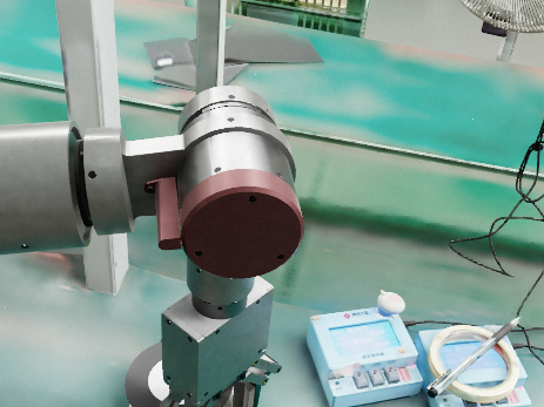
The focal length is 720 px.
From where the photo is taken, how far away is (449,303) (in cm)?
91.0

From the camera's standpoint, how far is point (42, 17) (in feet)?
4.769

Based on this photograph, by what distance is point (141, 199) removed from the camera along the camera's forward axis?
425 millimetres

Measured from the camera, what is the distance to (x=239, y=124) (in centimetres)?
40.3

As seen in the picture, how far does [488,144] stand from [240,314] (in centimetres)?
78.9

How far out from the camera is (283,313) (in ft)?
2.808

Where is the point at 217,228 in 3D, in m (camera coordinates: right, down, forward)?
(-0.028, 0.013, 0.378)

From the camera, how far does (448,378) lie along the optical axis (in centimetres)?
70.4

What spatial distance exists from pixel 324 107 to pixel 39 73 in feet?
1.618

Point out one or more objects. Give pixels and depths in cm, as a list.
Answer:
- blue tester [377,360]: 74.6 cm
- yellow tape roll [504,354]: 75.2 cm
- grey sheet [252,49]: 140.6 cm

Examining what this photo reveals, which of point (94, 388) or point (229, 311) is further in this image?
point (94, 388)

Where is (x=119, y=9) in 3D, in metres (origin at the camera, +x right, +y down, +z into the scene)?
(-0.309, -0.395, 1.508)

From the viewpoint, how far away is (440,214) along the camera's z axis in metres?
1.057

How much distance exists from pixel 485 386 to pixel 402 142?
1.752ft

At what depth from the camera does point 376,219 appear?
1.035 metres

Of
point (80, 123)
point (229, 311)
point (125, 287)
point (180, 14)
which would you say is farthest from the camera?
point (180, 14)

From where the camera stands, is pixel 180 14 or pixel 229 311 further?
pixel 180 14

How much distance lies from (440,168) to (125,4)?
777 mm
